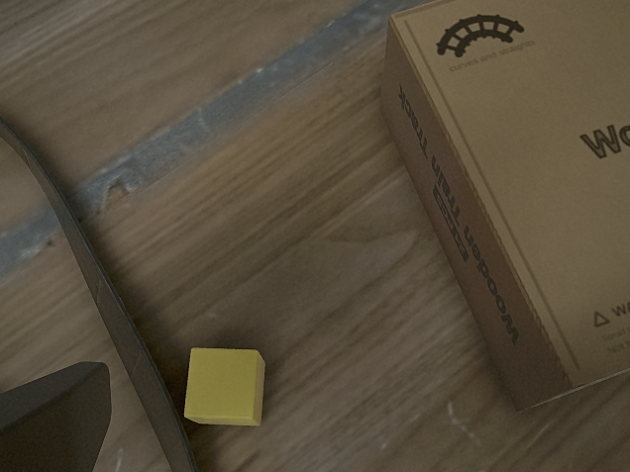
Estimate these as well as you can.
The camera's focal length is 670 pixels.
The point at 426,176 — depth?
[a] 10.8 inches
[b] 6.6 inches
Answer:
a
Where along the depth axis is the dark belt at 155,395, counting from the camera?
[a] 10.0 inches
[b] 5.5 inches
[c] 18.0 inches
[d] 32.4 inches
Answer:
a
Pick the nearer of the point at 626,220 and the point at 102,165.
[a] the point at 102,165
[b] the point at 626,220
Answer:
b
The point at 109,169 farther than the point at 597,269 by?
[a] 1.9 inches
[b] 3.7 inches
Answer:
b
